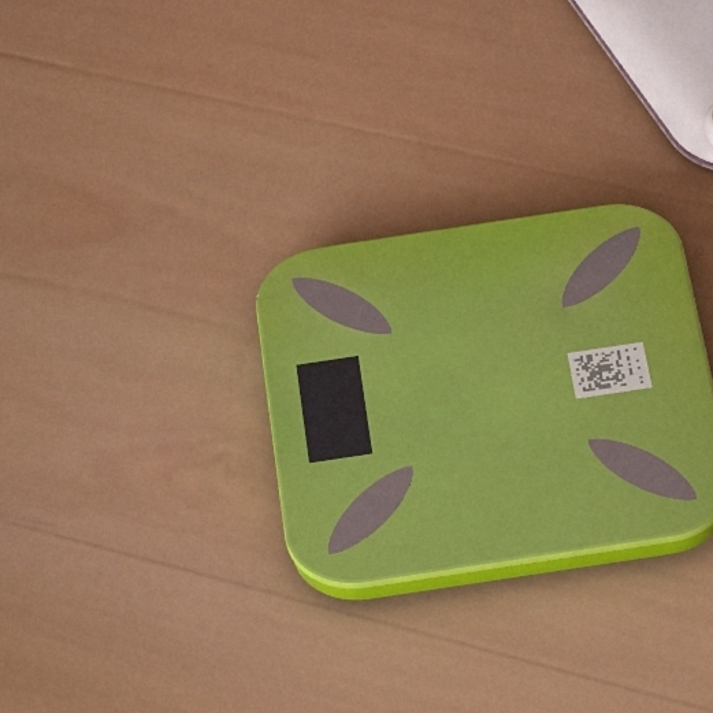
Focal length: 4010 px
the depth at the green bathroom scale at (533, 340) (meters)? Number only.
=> 2.32
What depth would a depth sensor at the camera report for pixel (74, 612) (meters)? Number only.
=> 2.25
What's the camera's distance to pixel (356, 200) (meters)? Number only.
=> 2.44
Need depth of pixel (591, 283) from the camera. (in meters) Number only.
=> 2.34
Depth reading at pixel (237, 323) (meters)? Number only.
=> 2.38
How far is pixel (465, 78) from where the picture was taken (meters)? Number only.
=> 2.49
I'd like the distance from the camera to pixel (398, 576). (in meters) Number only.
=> 2.22
